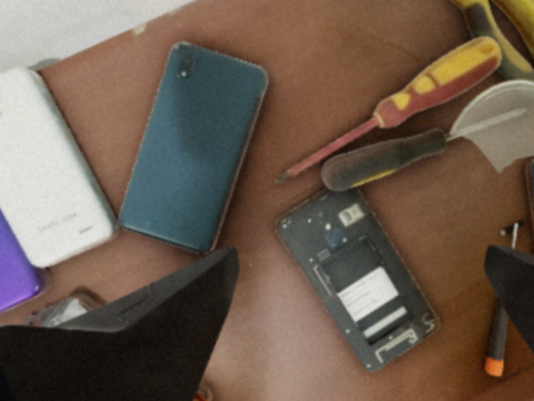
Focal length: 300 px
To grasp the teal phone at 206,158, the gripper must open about 0.07 metres.
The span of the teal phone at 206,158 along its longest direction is 0.14 metres.
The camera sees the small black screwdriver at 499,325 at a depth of 0.24 metres.
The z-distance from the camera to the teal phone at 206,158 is 0.22 metres.
